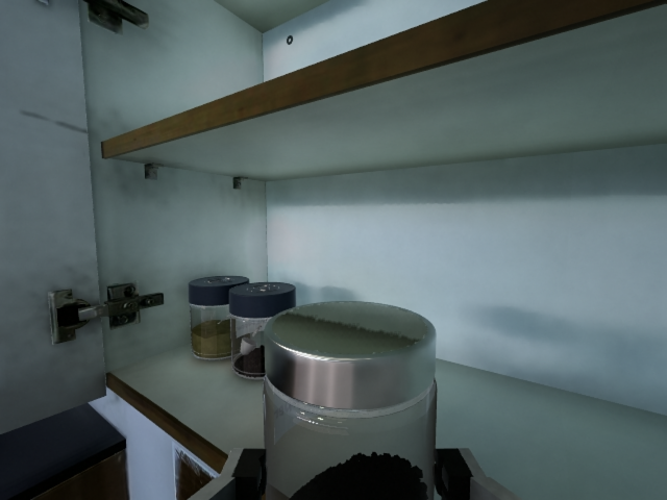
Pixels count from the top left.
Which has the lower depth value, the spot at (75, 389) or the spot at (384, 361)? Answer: The spot at (384, 361)
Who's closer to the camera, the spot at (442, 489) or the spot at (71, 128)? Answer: The spot at (442, 489)
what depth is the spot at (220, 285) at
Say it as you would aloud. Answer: Four hundred sixteen millimetres
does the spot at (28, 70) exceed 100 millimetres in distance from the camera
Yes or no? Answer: Yes
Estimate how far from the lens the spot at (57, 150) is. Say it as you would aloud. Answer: Three hundred forty-two millimetres
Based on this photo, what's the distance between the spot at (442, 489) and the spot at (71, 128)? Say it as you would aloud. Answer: Four hundred eighty-two millimetres
